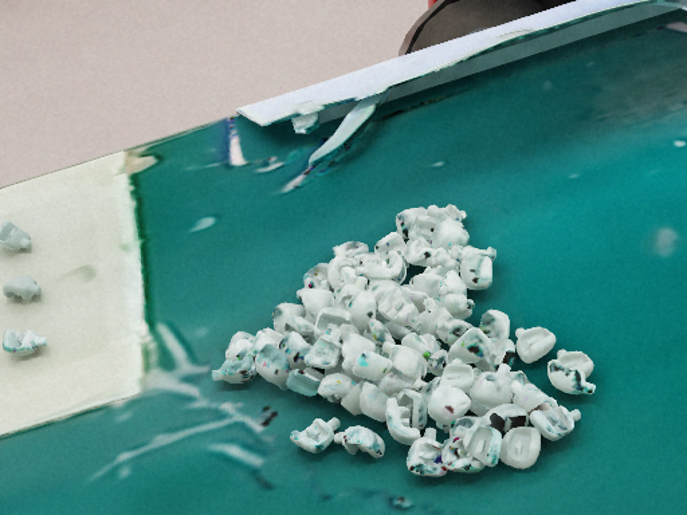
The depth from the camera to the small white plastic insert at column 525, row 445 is 39.0 cm.
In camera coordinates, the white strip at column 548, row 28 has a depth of 53.7 cm.
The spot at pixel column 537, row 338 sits 41.9 cm from the camera.
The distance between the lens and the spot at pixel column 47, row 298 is 50.2 cm.
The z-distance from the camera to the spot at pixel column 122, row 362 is 46.6 cm.
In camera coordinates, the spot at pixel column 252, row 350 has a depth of 43.8 cm.
